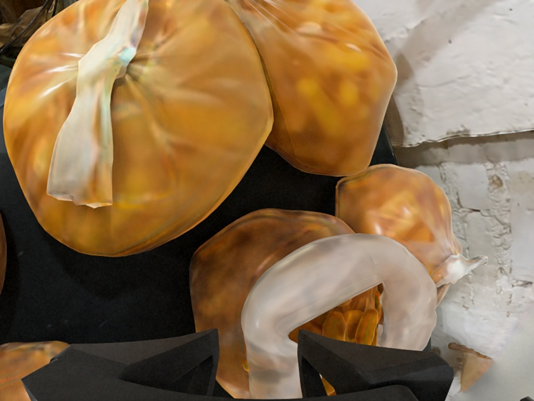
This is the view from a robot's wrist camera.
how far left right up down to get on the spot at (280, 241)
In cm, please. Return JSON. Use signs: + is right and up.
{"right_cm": 1.2, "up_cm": 4.1}
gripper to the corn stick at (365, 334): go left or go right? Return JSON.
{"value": "right"}
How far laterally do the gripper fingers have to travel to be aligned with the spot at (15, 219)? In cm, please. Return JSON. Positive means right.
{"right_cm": -18.5}
